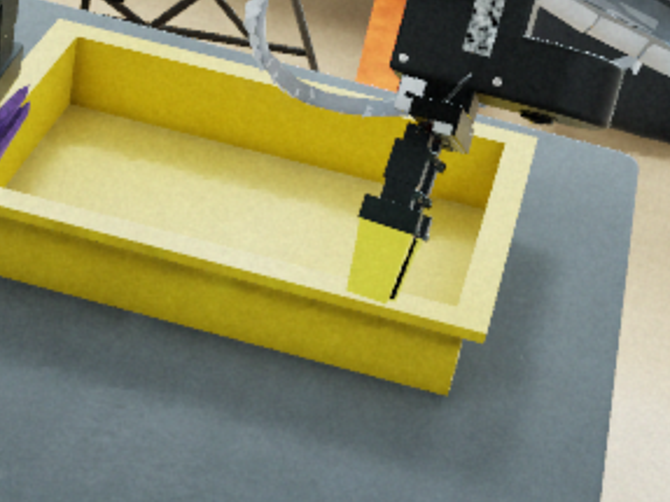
In terms of distance to the camera, between point (3,131) and point (248,330) the larger belongs to point (248,330).
The vector from point (10,180) to point (136,131) has a length of 0.13 metres.
Seen from the camera, point (10,180) lies at a depth of 1.36 metres.
The picture puts point (136,131) at a depth of 1.46 metres.
Point (92,73) and point (3,131) sit about 0.80 metres from each other.
